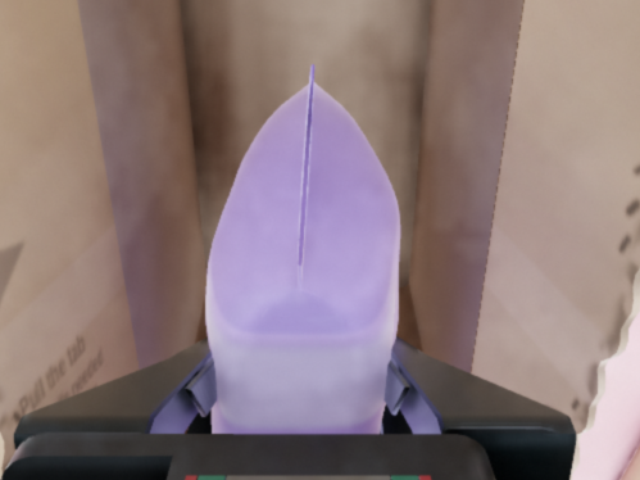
**Question:** In terms of distance from the camera, does the spot at column 372, row 190 exceed the purple white packet located at column 320, row 371?
**Answer:** Yep

**Question:** Tell me how far into the scene the spot at column 78, row 212 sits, measured from the camera. (in m) Roughly is fine. Tell me briefly.
**Answer:** Depth: 0.18m.

**Question:** How far back from the lens is the spot at column 371, row 68? (in m) Roughly is fine. Tell me briefly.
**Answer:** 0.32m.

**Question:** nearer the camera? the spot at column 571, row 50 or the spot at column 489, row 49
Tell me briefly.
**Answer:** The spot at column 571, row 50, I think.

**Question:** distance from camera to the spot at column 355, row 290? (in m) Roughly is fine. Tell me briefly.
**Answer:** The spot at column 355, row 290 sits about 0.13m away.

